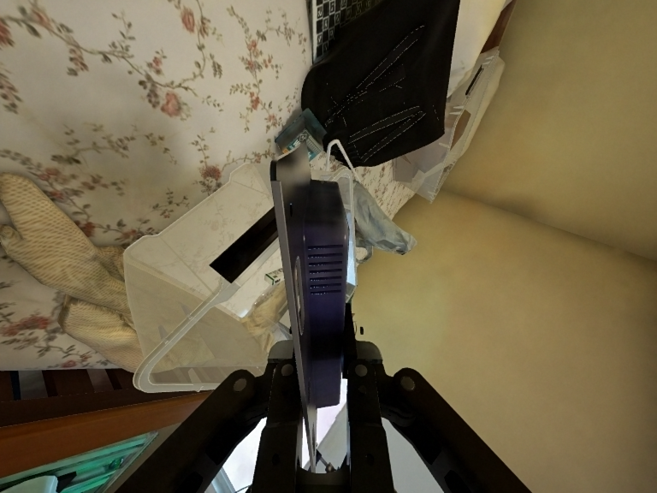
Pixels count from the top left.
(1) How far away does the spot at x=502, y=353 sit from the point where this was shot (centimeters)? A rough figure will do.
Solution: 124 cm
(2) Find the distance between the spot at x=371, y=334 and the camera. Measure in centimeters. A rough figure will do.
Solution: 140 cm
(3) How far apart are the spot at x=426, y=327 and the spot at x=502, y=353 in real space, point to point (centimeters)? A rough figure will do.
Solution: 44 cm
(4) Find out if the spot at x=426, y=327 is farther than 62 cm from the camera
Yes or no?
Solution: yes
(5) Camera-to-spot at x=596, y=421 range (centimeters)? A rough figure will do.
Solution: 103 cm
(6) Estimate depth: the spot at x=239, y=75. Measure in centimeters. A rough figure will do.
Solution: 36 cm
(7) Give the depth of the spot at x=29, y=222 relative to the camera. Measure in centimeters. A rough figure will do.
Solution: 24 cm
